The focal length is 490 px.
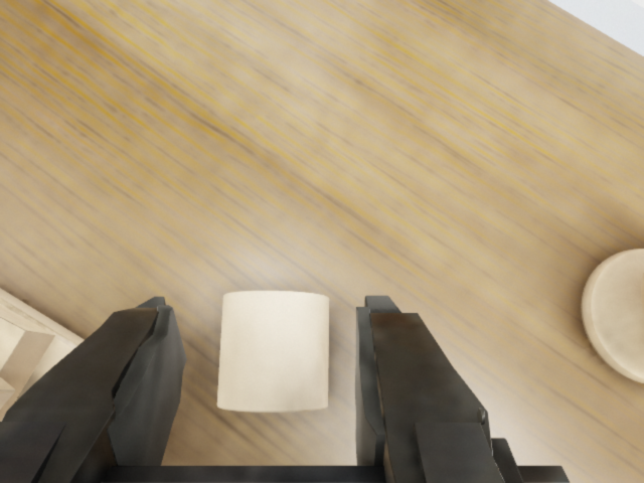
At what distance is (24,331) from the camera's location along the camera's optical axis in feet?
0.40

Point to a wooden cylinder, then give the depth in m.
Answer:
(282, 379), 0.120 m

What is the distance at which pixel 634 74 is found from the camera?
0.565 ft

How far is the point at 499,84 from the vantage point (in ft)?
0.56

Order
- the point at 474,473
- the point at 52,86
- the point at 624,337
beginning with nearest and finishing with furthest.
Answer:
the point at 474,473, the point at 624,337, the point at 52,86

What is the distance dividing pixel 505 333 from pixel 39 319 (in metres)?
0.14

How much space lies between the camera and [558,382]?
0.15 m

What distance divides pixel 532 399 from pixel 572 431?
14 millimetres

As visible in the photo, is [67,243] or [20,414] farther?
[67,243]

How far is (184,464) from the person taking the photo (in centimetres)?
14.3

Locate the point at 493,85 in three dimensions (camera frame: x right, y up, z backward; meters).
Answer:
(0.060, 0.055, -0.171)

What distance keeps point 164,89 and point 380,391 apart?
0.13 m

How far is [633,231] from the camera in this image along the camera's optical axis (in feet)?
0.52

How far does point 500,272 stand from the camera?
0.16m

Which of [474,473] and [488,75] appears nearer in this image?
[474,473]

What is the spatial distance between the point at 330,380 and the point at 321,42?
0.381 ft

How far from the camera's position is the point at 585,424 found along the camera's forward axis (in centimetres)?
14.6

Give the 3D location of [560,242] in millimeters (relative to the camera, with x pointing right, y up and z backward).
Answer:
(77, 0, -158)
